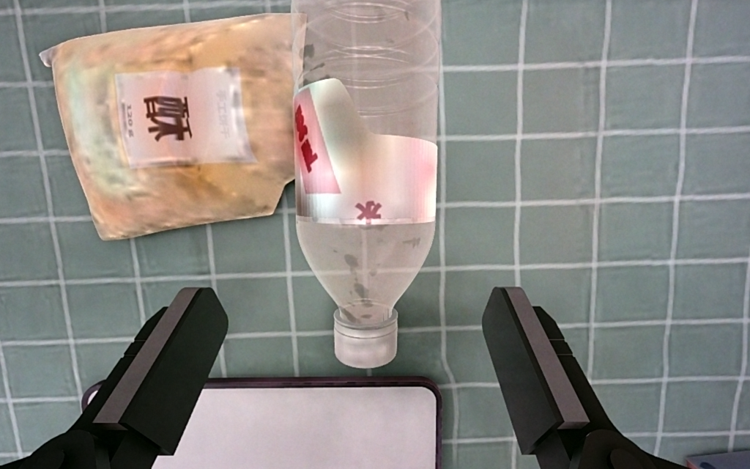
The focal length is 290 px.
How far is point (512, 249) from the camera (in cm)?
17.8
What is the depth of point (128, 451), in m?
0.06
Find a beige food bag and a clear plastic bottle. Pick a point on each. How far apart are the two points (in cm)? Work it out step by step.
Beige food bag: pixel (188, 132), depth ~ 14.6 cm
Clear plastic bottle: pixel (363, 113), depth ~ 10.6 cm
Gap in the image plane ~ 8.9 cm
Depth gap = 14.6 - 10.6 = 4.0 cm
Distance = sqrt(gap in the image plane**2 + depth gap**2) = sqrt(8.9**2 + 4.0**2) = 9.8 cm
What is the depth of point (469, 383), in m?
0.19
